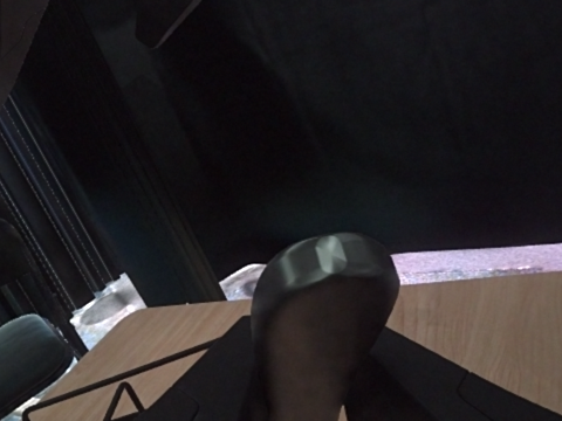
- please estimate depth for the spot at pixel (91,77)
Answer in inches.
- 55.4 inches
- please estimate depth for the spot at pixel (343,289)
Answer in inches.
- 2.4 inches
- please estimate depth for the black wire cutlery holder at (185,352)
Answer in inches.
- 9.2 inches
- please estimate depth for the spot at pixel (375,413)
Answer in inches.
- 3.3 inches
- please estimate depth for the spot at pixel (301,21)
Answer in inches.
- 50.3 inches
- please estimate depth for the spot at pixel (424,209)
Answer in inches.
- 54.6 inches
